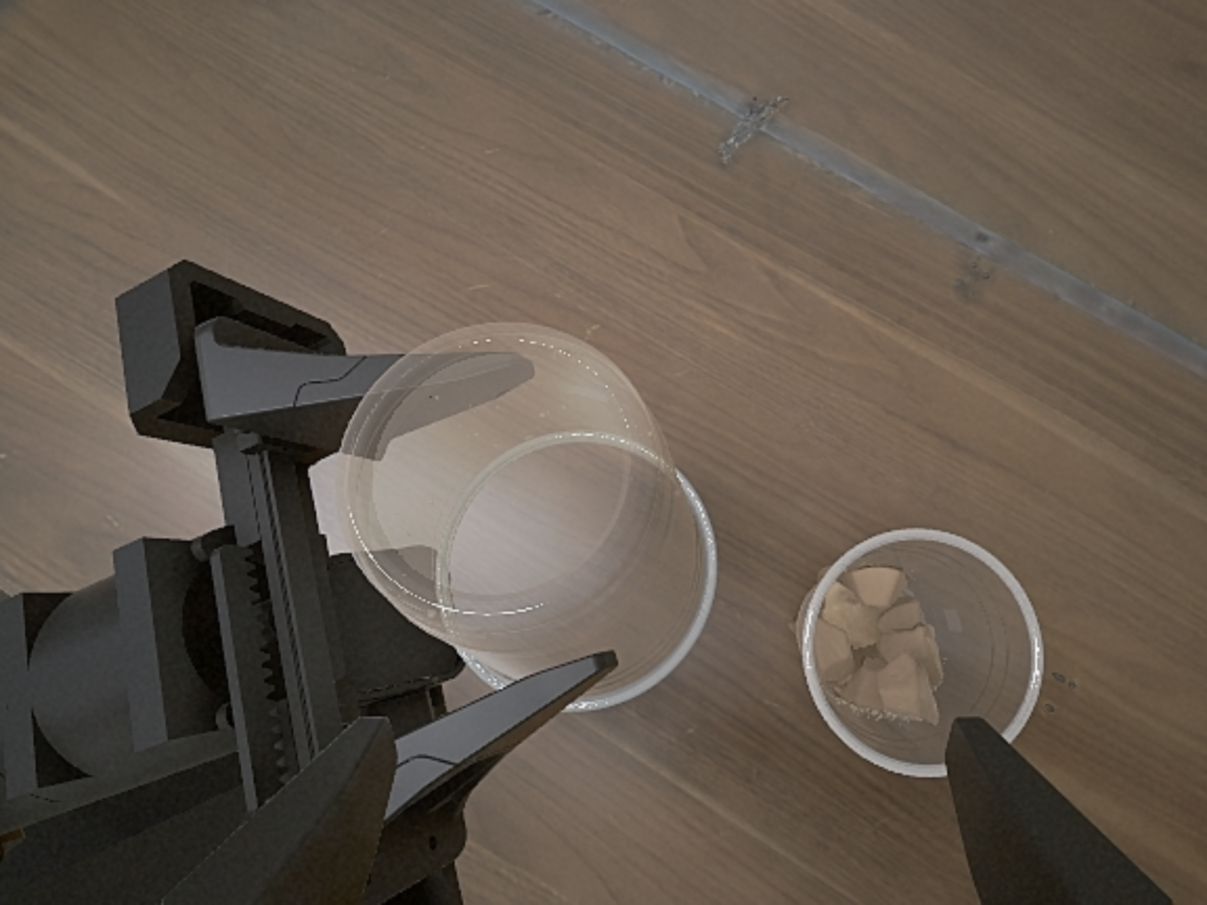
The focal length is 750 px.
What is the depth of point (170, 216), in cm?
45.4
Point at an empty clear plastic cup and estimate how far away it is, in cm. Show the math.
Position in the image: (497, 424)
Endpoints: (421, 628), (645, 404)
Apparent size = sqrt((645 - 421)^2 + (628 - 404)^2) = 317 px
Real size: about 5.7 cm
Depth = focal length * real size / apparent size = 750 * 5.7 / 317 = 13.5 cm
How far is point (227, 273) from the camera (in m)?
0.449
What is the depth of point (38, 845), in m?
0.470
